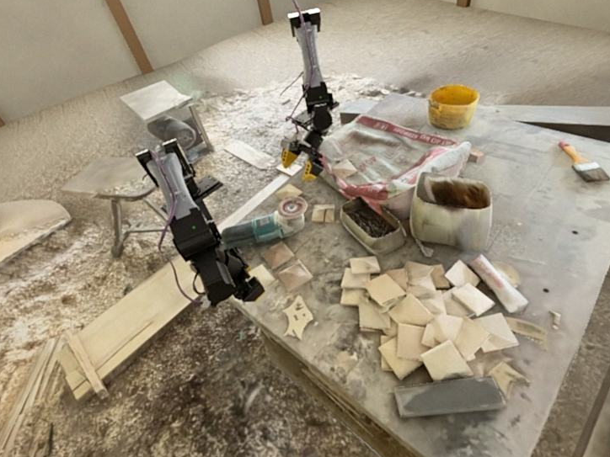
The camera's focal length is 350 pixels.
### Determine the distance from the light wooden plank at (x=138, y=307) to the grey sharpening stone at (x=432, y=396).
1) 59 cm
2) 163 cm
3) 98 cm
2

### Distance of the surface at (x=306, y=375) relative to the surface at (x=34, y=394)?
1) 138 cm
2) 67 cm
1

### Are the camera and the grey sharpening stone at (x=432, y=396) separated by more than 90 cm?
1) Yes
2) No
2

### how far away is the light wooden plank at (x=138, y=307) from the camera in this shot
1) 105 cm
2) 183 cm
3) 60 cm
2

